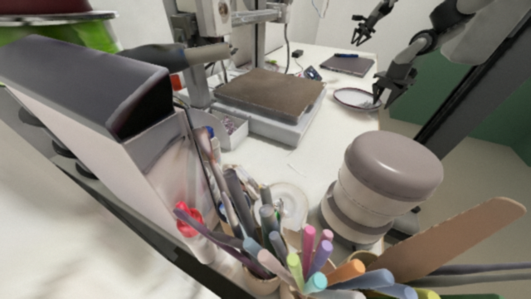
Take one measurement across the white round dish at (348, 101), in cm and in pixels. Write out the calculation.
Physical size ≈ 18.4 cm
Edges: (333, 92), (379, 107)
Apparent size = sqrt((379 - 333)^2 + (107 - 92)^2) = 48 px
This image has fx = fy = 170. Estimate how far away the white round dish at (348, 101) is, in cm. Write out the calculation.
Depth = focal length * physical size / apparent size = 170 * 18.4 / 48 = 65.2 cm
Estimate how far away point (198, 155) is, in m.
0.185
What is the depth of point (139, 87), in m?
0.112
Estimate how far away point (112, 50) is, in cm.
27.4
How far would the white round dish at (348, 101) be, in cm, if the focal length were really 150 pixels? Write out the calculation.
Depth = focal length * physical size / apparent size = 150 * 18.4 / 48 = 57.5 cm
